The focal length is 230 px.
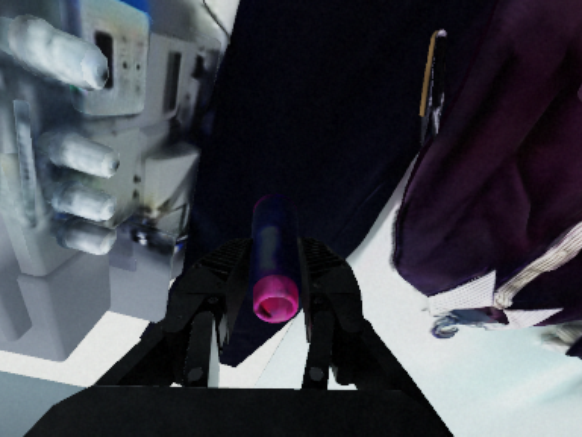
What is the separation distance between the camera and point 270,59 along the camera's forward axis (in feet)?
0.788

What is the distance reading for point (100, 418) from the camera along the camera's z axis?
1.67 inches

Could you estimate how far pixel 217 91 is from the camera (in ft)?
0.850

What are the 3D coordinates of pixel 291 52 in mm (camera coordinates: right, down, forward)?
(0, -168, 232)

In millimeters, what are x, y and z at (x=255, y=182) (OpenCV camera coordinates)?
(-47, -47, 299)

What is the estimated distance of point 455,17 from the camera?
0.708 ft

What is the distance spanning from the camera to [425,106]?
25.1cm

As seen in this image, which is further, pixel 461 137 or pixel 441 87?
pixel 461 137

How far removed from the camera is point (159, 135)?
0.226 metres

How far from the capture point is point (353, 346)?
0.081 meters

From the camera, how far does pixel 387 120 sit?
263mm

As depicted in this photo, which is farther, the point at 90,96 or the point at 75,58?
the point at 90,96

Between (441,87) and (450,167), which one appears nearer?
(441,87)

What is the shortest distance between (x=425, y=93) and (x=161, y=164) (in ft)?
0.933

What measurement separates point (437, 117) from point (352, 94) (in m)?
0.102

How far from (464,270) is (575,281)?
0.584ft

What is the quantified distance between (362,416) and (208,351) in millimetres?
48
